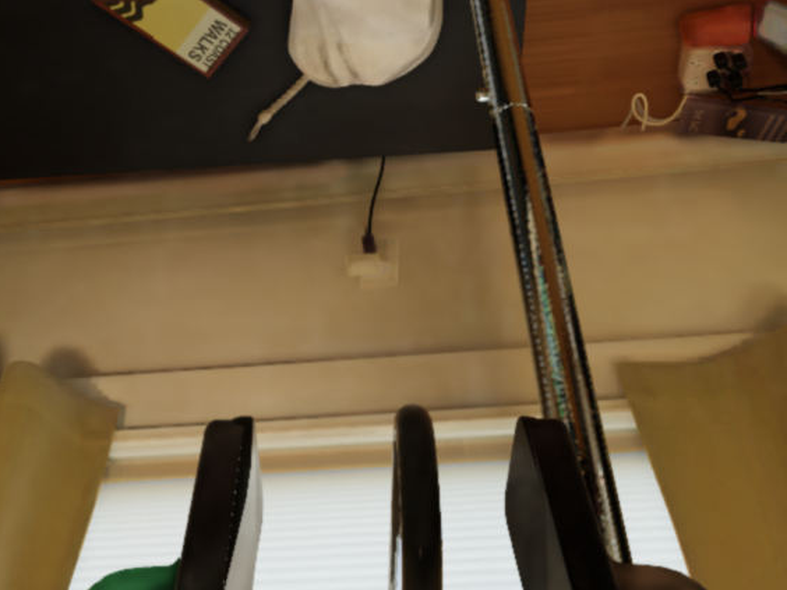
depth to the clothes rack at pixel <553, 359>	38.4 cm.
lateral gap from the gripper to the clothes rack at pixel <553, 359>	8.9 cm to the right.
